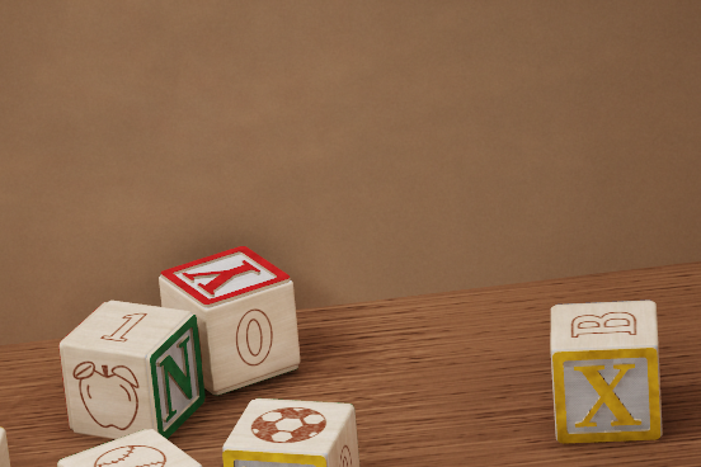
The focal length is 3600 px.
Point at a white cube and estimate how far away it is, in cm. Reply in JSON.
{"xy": [154, 362], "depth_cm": 101.4}
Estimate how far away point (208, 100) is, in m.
1.064
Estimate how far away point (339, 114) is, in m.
1.069
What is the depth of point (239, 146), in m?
1.071
